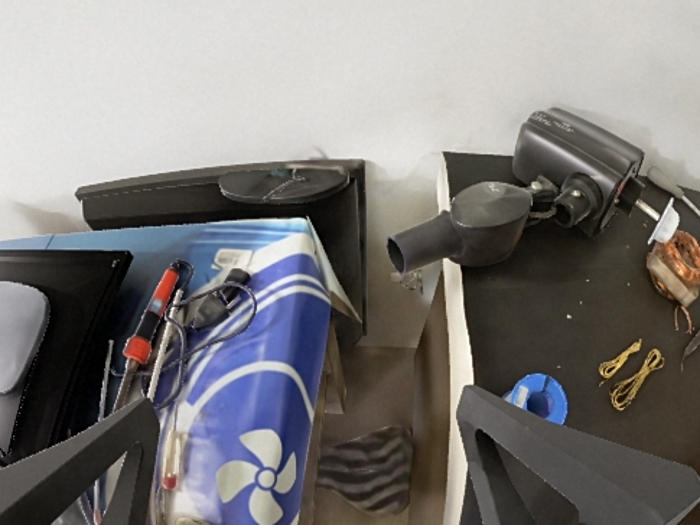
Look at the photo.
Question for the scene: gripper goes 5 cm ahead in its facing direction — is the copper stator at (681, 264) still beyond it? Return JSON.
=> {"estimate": true}
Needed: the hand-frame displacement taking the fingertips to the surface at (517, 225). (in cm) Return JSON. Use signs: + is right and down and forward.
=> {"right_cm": 18.8, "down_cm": -1.4, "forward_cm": 18.5}
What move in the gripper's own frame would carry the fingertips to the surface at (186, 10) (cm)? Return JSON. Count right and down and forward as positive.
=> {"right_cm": -13.3, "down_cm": -24.5, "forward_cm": 34.5}
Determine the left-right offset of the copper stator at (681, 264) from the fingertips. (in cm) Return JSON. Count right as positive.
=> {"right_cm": 40.2}
